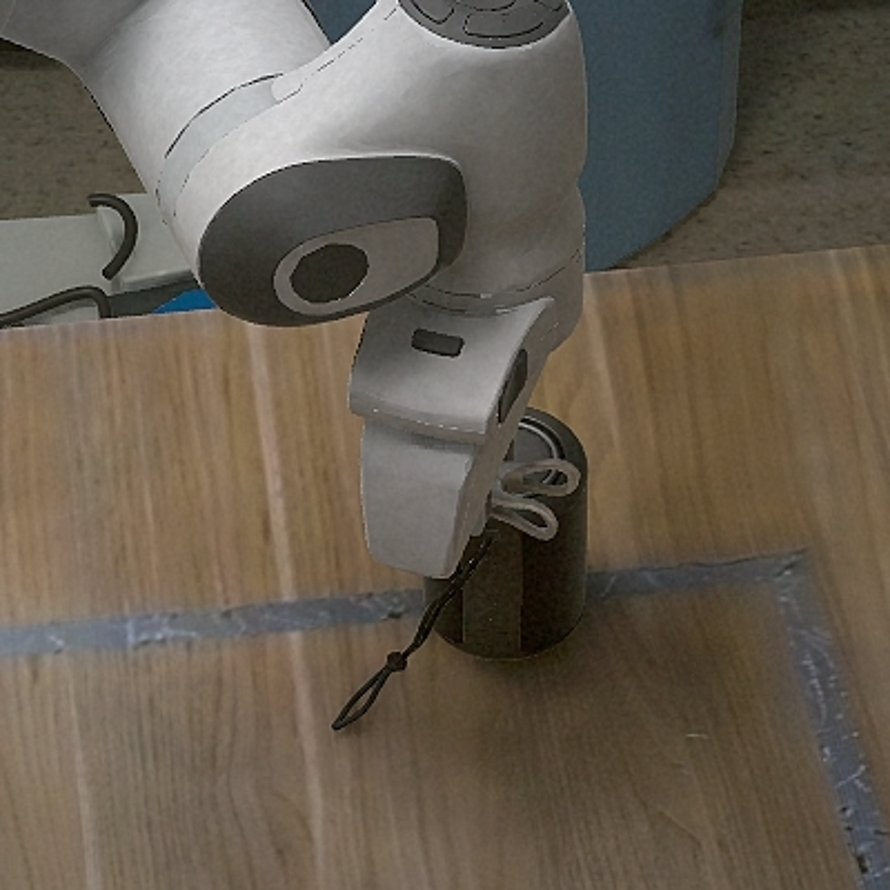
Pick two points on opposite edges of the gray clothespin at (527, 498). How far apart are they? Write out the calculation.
Actual size ≈ 3.4 cm
Edges: (515, 527), (546, 458)
Size in the image = √((546 - 515)² + (527 - 458)²) = 76 px
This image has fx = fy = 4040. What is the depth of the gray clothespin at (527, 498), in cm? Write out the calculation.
Distance = focal length · actual size / size in the image = 4040 · 3.4 / 76 = 180.7 cm
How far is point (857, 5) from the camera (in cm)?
359.8
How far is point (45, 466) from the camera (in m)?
2.040
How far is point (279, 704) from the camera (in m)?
1.925
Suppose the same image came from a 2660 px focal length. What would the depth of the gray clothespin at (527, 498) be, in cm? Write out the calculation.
Distance = focal length · actual size / size in the image = 2660 · 3.4 / 76 = 119.0 cm
